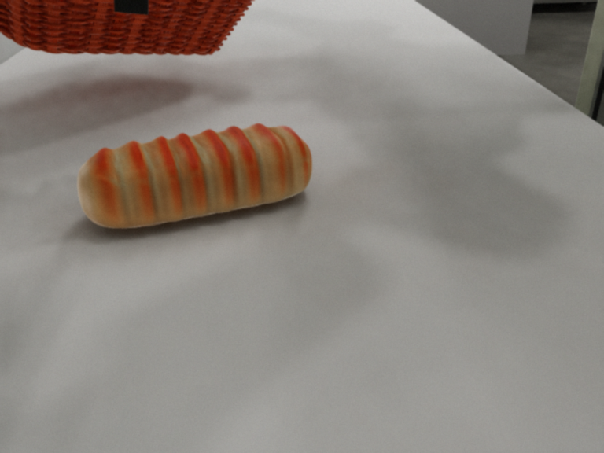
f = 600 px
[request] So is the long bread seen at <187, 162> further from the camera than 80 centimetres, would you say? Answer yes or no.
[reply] No.
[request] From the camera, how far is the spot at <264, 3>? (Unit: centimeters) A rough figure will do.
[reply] 108 centimetres.
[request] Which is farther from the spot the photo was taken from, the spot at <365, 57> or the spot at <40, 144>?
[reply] The spot at <365, 57>.
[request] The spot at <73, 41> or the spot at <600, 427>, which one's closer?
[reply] The spot at <600, 427>.
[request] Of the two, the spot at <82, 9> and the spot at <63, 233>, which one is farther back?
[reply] The spot at <82, 9>.
